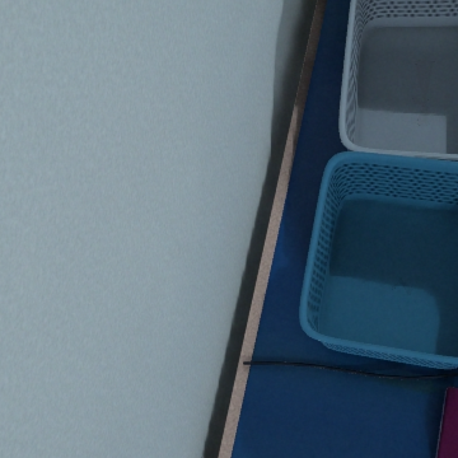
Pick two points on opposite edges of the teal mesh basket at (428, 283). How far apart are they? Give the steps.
Actual size ~ 22.4 cm
Edges: (392, 361), (417, 157)
Apparent size = sqrt((417 - 392)**2 + (361 - 157)**2) = 206 px
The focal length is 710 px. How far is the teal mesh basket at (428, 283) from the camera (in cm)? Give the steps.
Depth = focal length * actual size / apparent size = 710 * 22.4 / 206 = 77.2 cm
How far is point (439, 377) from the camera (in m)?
0.80
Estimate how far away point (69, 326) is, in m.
0.46
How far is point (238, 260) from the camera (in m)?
0.91
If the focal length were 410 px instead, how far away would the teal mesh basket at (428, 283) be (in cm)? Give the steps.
Depth = focal length * actual size / apparent size = 410 * 22.4 / 206 = 44.6 cm
